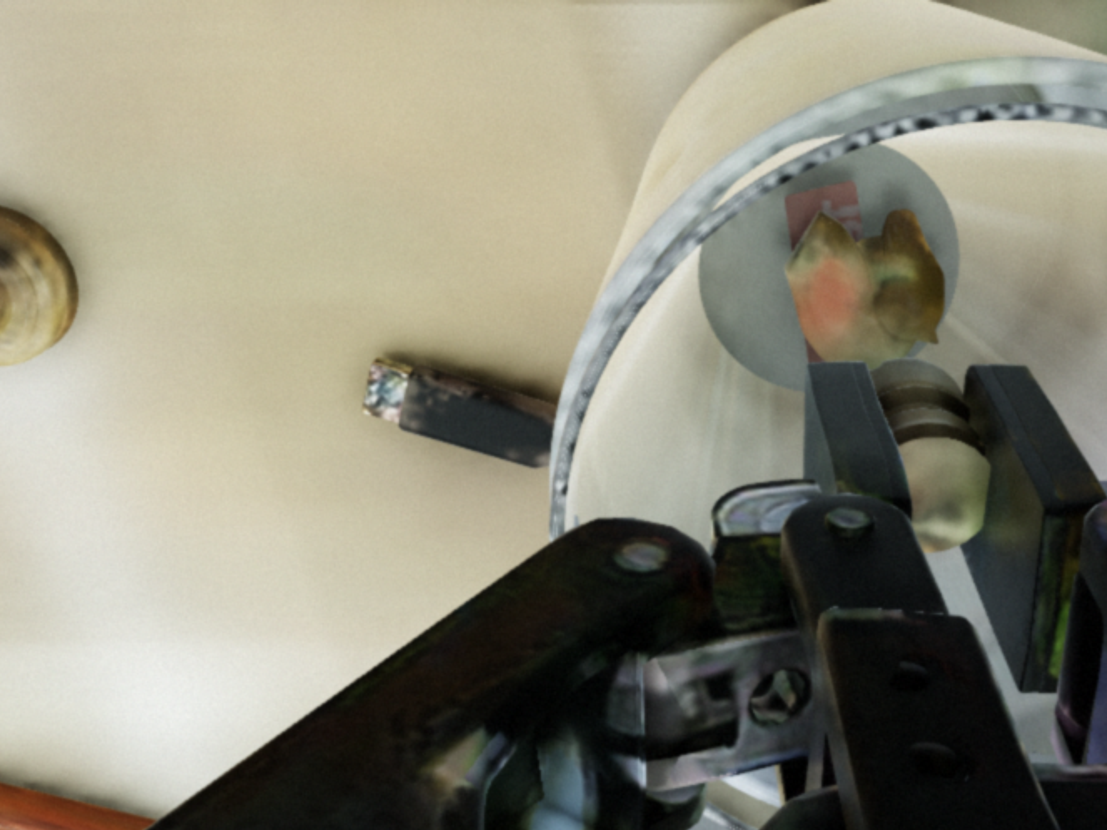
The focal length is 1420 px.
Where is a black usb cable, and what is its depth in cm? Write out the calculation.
Position in the image: (393, 384)
Endpoints: (451, 443), (470, 379)
Size in pixels = √((470 − 451)² + (443 − 379)²) = 67 px
Physical size ≈ 1.3 cm
Distance from the camera = focal length × physical size / size in pixels = 1420 × 1.3 / 67 = 27.6 cm
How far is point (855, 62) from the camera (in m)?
0.16
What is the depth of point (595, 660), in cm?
10.9
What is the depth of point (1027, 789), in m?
0.09
